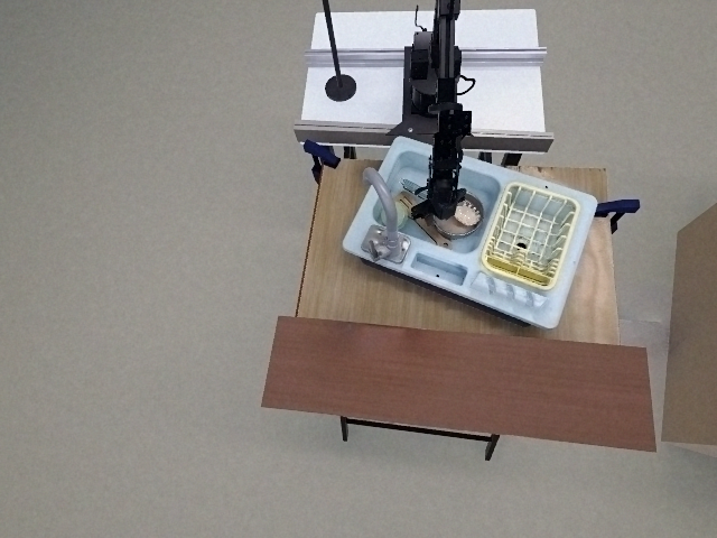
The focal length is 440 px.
Input: Work out how far the blue toy sink at pixel 369,231 is from the yellow basket at pixel 523,271.
[A] 0.41 m
[B] 0.19 m
[C] 0.28 m
Output: [C]
Input: In this image, is the yellow basket at pixel 523,271 narrower than 0.2 m?
[A] Yes
[B] No
Output: [A]
